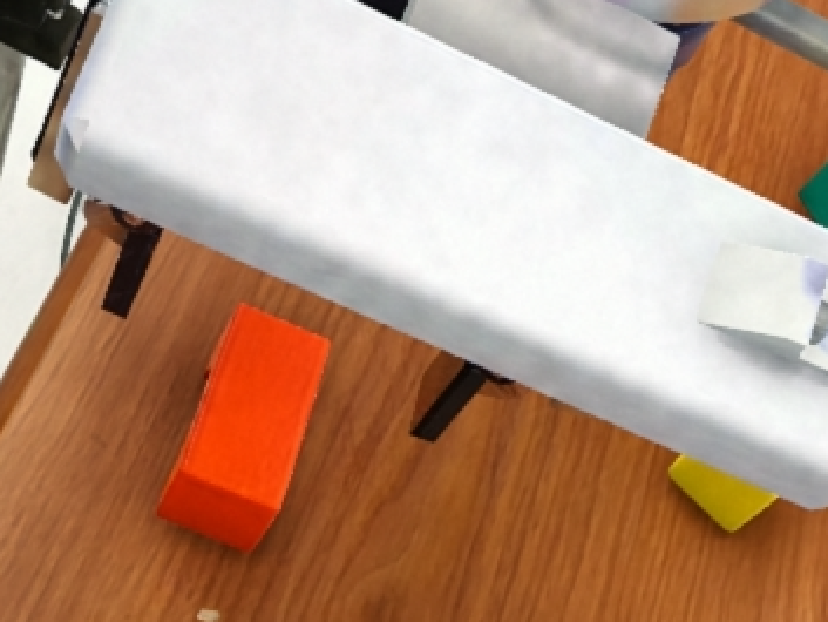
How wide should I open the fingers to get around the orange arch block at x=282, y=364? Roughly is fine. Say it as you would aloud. Three centimetres
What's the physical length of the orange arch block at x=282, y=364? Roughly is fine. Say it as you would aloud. Six centimetres
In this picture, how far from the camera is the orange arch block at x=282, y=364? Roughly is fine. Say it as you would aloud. Forty-three centimetres
